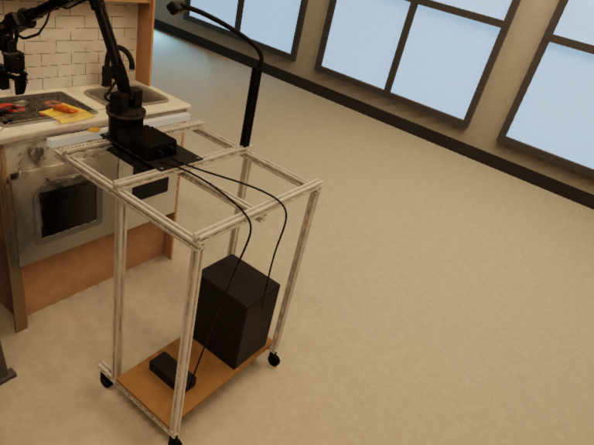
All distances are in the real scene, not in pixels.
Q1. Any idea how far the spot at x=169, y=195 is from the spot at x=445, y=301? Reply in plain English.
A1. About 1.30 m apart.

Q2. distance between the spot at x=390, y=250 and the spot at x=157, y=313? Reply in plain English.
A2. Somewhere around 1.24 m.

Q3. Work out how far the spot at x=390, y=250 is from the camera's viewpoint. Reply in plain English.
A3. 2.46 m.

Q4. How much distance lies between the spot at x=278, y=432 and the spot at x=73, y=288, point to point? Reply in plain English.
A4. 0.89 m or so.

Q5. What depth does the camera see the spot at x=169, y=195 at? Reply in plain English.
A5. It's about 1.83 m away.

